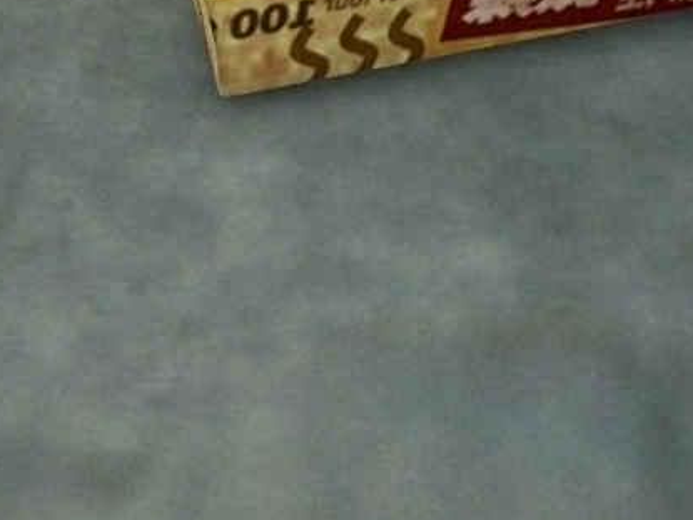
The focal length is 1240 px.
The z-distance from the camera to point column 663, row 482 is 20 cm.
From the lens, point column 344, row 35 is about 27 cm away.
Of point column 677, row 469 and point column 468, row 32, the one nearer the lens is point column 677, row 469.
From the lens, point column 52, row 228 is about 24 cm away.
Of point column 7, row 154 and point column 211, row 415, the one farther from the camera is point column 7, row 154.
